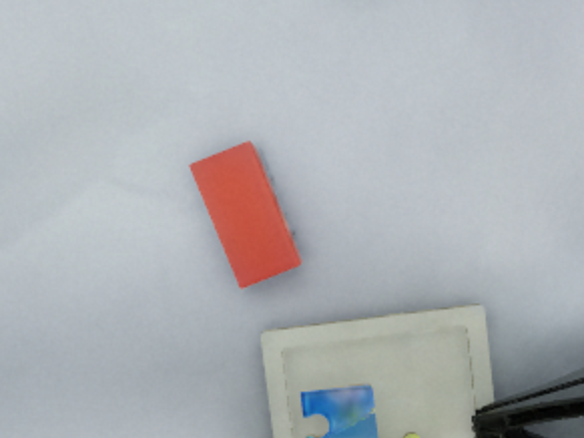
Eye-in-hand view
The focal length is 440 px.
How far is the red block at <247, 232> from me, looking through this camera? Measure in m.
0.202 meters

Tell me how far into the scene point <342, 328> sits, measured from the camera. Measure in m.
0.208 meters

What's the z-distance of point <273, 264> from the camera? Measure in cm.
20.1 centimeters

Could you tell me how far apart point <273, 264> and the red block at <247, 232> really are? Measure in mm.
18 millimeters

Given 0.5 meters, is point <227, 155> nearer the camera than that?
yes

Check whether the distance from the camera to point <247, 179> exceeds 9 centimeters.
yes

